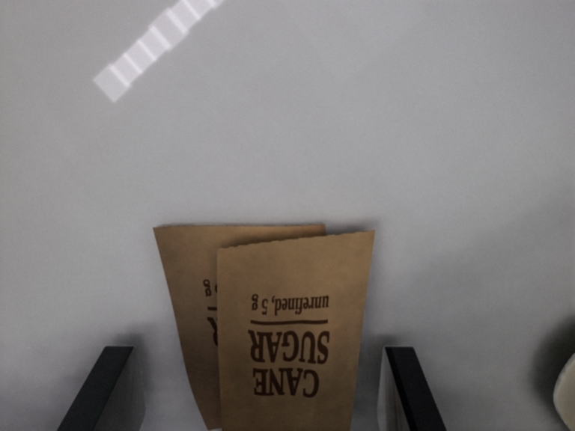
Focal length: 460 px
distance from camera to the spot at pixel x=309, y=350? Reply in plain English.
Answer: Around 0.106 m.
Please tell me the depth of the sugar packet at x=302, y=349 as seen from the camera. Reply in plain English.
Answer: Approximately 0.106 m.
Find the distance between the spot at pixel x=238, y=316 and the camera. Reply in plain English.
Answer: Roughly 0.105 m from the viewpoint.
